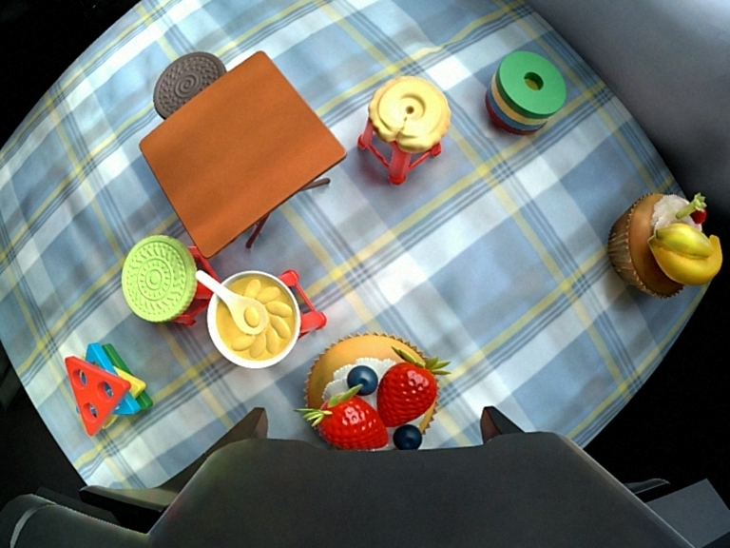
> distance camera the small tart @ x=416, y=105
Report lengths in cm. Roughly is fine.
18
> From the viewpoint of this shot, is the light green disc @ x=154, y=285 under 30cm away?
Yes
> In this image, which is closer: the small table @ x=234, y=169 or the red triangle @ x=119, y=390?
small table
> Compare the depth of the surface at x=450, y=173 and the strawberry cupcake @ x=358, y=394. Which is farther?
surface at x=450, y=173
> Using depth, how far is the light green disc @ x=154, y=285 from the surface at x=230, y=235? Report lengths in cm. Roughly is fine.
6
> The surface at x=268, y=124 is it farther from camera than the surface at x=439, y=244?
No
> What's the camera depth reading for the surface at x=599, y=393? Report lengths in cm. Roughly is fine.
22
